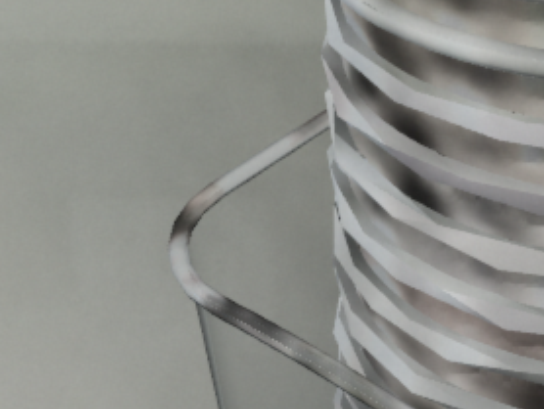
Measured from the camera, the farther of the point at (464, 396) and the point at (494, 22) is the point at (464, 396).
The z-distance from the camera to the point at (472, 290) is 18.8 centimeters.
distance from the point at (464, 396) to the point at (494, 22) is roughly 5.9 centimeters
